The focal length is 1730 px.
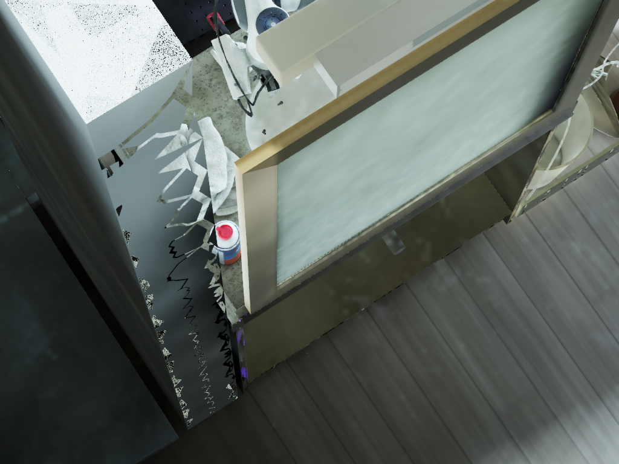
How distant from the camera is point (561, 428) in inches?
175.21

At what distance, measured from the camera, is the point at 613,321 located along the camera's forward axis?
4.527 metres

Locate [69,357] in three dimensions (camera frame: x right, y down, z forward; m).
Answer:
(-0.615, 0.324, 4.437)

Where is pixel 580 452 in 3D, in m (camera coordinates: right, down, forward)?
(0.694, 0.565, 4.435)

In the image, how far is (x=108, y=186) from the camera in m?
2.357

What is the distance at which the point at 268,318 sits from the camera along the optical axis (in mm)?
4394

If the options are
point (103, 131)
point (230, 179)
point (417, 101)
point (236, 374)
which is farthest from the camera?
point (236, 374)

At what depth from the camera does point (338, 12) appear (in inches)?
103.00

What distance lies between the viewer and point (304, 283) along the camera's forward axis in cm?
367.1

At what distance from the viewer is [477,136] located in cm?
344.2

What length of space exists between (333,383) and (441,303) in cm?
35.4

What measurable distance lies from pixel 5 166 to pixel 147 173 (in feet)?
7.268

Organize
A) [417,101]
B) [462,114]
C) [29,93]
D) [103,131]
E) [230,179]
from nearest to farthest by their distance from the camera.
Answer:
[103,131]
[29,93]
[417,101]
[462,114]
[230,179]

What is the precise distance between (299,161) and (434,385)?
69.83 inches

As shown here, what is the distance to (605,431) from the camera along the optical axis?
445.0cm

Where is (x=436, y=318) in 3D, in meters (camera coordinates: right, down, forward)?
(0.331, 0.225, 4.522)

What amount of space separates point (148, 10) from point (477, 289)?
2525mm

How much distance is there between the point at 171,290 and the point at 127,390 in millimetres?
1406

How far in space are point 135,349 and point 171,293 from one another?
56.28 inches

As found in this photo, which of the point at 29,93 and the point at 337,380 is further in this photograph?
the point at 337,380

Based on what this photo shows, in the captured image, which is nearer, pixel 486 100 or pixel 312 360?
pixel 486 100

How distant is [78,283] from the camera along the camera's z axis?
449.0cm

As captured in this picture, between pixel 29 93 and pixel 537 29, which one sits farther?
pixel 537 29
